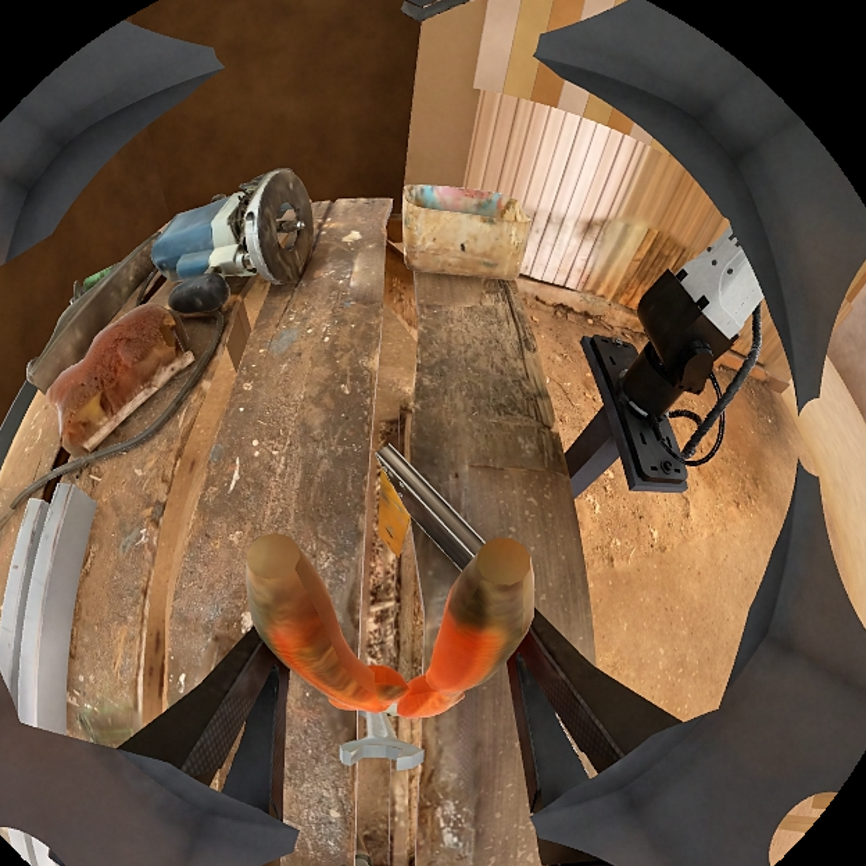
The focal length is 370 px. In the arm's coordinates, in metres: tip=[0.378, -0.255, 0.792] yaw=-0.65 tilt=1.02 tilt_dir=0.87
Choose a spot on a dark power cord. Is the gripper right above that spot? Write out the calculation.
Dark power cord: at (176, 403)
Going straight down, the gripper lands at: (374, 652)
Gap right in the image ≈ -0.202 m
Gap up in the image ≈ 0.217 m
Image right, in the arm's axes = (cos(yaw), sin(yaw)) = (cos(-0.65), sin(-0.65)) = (0.796, -0.605)
Image up, in the arm's axes = (-sin(yaw), cos(yaw)) = (0.605, 0.796)
Move = gap right × image right + gap up × image up = -0.202 × (0.796, -0.605) + 0.217 × (0.605, 0.796) = (-0.030, 0.295) m
Target = tip + move = (0.378, -0.255) + (-0.030, 0.295) = (0.348, 0.040) m
Length of the move = √((-0.030)² + 0.295²) = 0.297 m
Lined up (within 0.02 m)? 0.297 ≥ 0.02, so no
